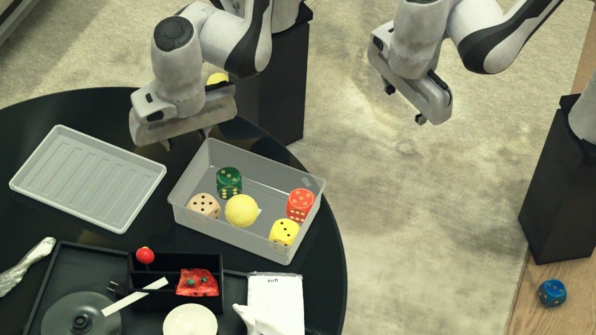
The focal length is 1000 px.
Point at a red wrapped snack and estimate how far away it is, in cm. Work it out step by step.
Pixel: (201, 283)
Edges: (179, 282), (217, 282)
Size in pixels = 217 − 179 = 38 px
Physical size ≈ 6.6 cm
Depth = focal length × physical size / size in pixels = 1000 × 6.6 / 38 = 173.7 cm
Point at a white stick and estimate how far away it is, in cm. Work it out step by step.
Pixel: (127, 300)
Edges: (103, 313), (143, 292)
Size in pixels = √((143 − 103)² + (313 − 292)²) = 45 px
Physical size ≈ 8.0 cm
Depth = focal length × physical size / size in pixels = 1000 × 8.0 / 45 = 177.8 cm
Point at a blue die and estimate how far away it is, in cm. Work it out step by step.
Pixel: (549, 296)
Edges: (549, 279), (556, 306)
Size in pixels = √((556 − 549)² + (306 − 279)²) = 28 px
Physical size ≈ 6.6 cm
Depth = focal length × physical size / size in pixels = 1000 × 6.6 / 28 = 235.7 cm
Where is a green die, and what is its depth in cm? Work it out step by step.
Pixel: (230, 185)
Edges: (216, 184), (242, 182)
Size in pixels = √((242 − 216)² + (184 − 182)²) = 26 px
Physical size ≈ 5.0 cm
Depth = focal length × physical size / size in pixels = 1000 × 5.0 / 26 = 192.3 cm
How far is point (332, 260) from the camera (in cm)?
190.4
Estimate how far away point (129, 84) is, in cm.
272.3
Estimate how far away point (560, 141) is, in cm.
217.4
